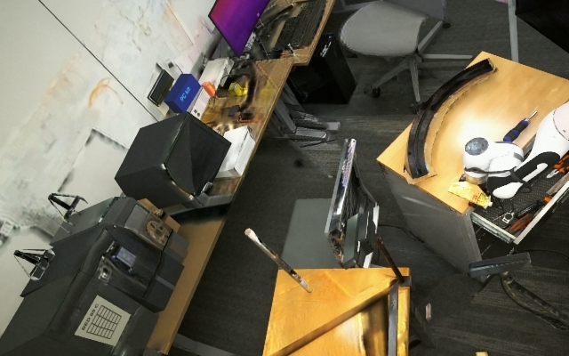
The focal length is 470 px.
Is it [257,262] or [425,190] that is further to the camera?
[257,262]

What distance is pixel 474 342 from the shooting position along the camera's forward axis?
2.327 meters

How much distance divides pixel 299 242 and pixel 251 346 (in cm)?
79.2

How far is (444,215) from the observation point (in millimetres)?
1941

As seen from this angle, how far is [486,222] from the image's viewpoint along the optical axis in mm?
1795

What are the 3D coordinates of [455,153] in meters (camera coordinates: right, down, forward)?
(0.696, -0.099, 1.925)

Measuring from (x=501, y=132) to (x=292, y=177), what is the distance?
68.85 inches

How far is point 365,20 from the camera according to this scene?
10.692ft

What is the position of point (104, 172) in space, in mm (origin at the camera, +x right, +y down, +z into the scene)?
(-985, -32, 2588)

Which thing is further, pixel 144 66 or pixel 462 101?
pixel 144 66

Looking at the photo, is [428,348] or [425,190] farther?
[428,348]

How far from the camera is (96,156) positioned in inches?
99.95

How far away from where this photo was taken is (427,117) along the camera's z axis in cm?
198.8

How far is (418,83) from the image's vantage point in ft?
10.785

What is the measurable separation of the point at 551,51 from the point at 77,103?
2897mm

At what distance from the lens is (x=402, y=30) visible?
304.2 centimetres

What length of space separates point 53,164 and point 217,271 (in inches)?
52.72
